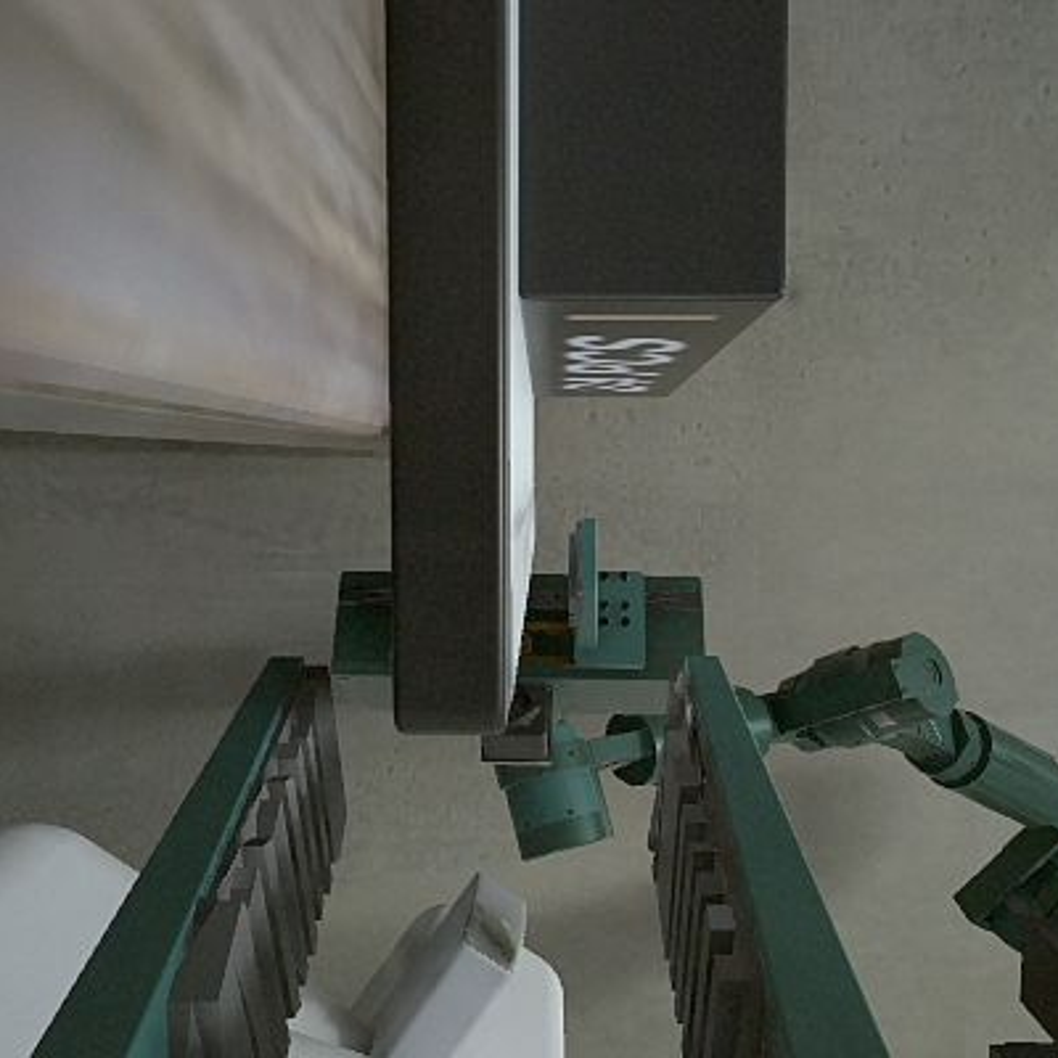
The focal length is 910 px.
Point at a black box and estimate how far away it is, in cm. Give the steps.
Location: (633, 210)
Opposite edges: (519, 198), (784, 198)
Apparent size = 784 - 519 = 265 px
True size ≈ 3.9 cm
Depth = focal length * true size / apparent size = 910 * 3.9 / 265 = 13.4 cm
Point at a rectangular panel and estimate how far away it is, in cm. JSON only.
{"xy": [456, 495], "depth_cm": 9.0}
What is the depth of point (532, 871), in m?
1.050
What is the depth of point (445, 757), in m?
1.039
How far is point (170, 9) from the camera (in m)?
0.038
